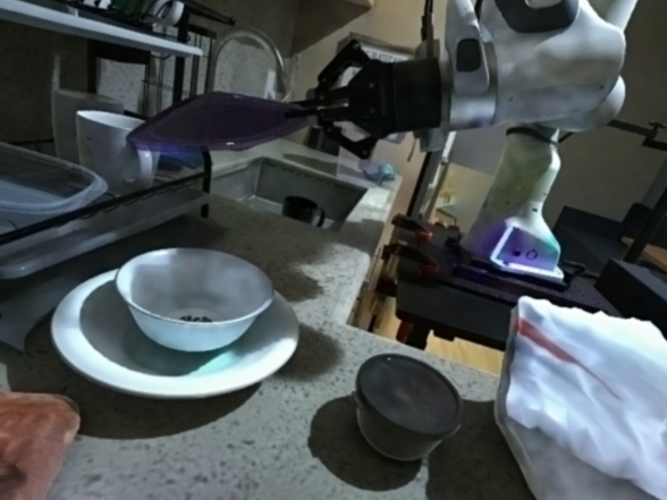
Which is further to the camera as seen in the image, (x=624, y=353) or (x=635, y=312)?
(x=635, y=312)

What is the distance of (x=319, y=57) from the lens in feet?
5.474

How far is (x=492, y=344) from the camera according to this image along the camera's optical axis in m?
0.623

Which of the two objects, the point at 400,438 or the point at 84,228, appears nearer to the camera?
the point at 400,438

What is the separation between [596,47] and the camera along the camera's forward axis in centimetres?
37.7

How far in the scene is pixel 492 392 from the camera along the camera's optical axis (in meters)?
0.478

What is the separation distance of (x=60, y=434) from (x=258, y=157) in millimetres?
1163

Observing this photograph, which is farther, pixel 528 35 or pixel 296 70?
pixel 296 70

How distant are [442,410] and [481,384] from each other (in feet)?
0.546

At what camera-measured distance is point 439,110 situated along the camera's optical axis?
417 millimetres

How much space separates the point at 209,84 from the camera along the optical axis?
3.516ft

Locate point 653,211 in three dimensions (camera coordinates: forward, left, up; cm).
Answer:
(104.7, -88.3, 10.6)

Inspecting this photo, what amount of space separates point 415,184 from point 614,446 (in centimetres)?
152.3

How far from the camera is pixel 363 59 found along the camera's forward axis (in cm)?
43.8

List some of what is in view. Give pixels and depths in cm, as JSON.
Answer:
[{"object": "purple lid", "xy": [209, 117], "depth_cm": 42.1}, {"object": "white cloth", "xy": [590, 381], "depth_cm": 34.3}, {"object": "white bowl", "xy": [187, 290], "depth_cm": 47.0}, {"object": "black dish rack", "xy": [214, 14], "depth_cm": 58.5}]

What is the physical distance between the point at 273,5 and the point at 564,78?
4.301ft

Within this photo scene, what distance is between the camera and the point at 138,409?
1.124 feet

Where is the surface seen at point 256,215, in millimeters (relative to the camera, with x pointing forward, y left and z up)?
(839, 158, 71)
